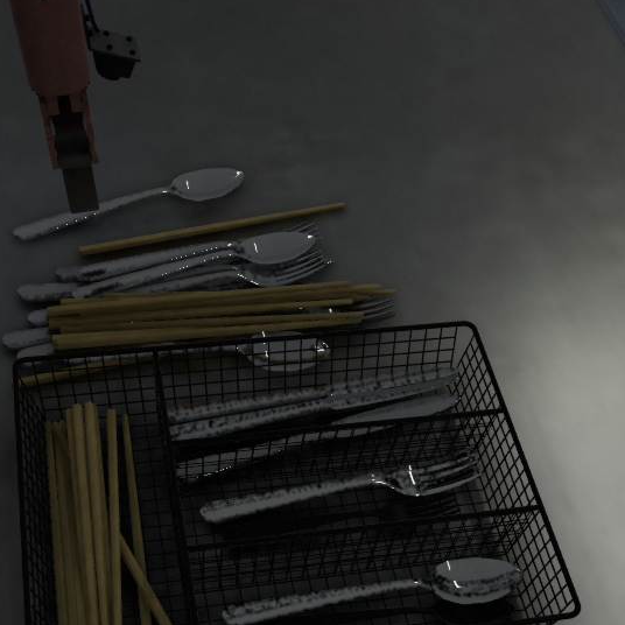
Query: How far apart are the silver spoon at (489, 574) and the black wire cutlery basket at (184, 567) in real space, point to point? No need to be exact.
Result: 0.20 metres
Query: Which is farther away in this picture, the silver spoon at (489, 574) or the silver utensil at (152, 259)?
Result: the silver utensil
Query: State how much farther from the camera point (477, 49) is than point (449, 290). No need to be exact.
Result: 0.26 metres
